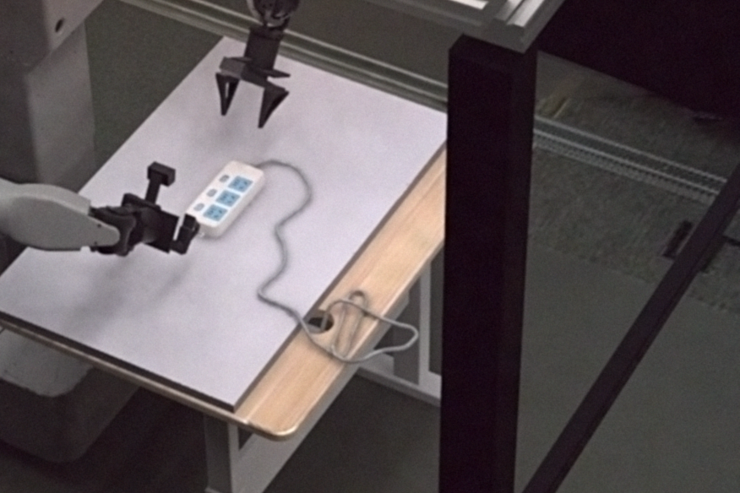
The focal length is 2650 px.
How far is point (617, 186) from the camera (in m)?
5.595
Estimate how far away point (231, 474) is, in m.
4.511
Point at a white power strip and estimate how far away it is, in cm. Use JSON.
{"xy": [221, 204], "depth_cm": 459.0}
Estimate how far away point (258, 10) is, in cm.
454.1
